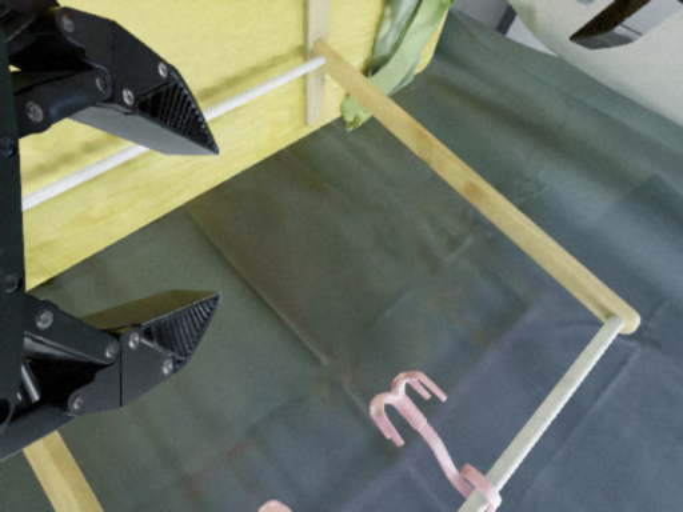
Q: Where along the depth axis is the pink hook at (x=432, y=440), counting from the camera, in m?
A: 0.297m
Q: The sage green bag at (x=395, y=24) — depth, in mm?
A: 532mm
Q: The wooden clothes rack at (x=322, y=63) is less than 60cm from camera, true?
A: yep
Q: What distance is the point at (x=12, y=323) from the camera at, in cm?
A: 6.8cm
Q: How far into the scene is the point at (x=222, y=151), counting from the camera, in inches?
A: 20.6in
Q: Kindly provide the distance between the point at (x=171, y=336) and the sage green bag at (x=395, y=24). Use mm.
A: 544mm
